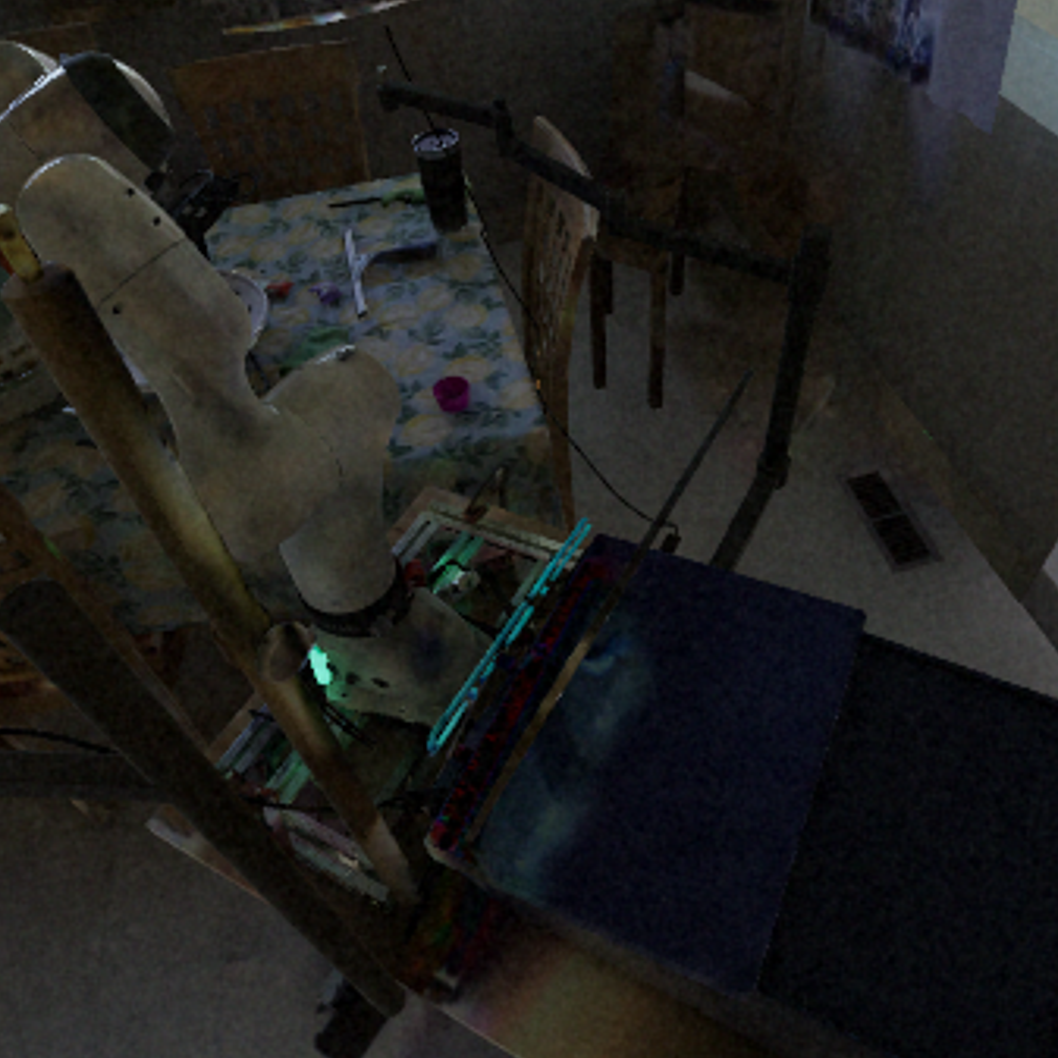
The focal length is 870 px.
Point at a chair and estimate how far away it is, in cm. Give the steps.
Position in the image: (193, 86)
Endpoints: (198, 137), (357, 110)
Size in the image = sqrt((357 - 198)^2 + (137 - 110)^2) = 161 px
Physical size: about 37.6 cm
Depth = focal length * physical size / size in the image = 870 * 37.6 / 161 = 203.2 cm
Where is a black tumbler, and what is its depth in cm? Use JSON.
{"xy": [441, 193], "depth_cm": 166.2}
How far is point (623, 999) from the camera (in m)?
0.86
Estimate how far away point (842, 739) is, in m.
0.80
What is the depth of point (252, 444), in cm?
75.6
